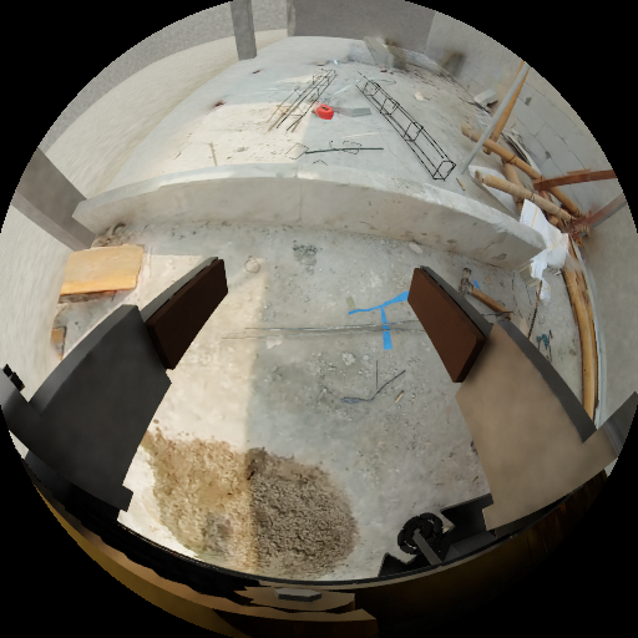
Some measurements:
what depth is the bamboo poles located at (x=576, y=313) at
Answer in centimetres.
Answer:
58.3 centimetres
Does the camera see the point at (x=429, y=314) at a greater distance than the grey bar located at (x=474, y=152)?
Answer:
no
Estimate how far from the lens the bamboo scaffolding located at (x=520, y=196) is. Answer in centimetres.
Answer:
61.9 centimetres
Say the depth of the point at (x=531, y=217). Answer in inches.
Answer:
24.0 inches
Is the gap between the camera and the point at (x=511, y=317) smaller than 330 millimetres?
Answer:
no
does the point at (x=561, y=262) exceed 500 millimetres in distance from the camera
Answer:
yes
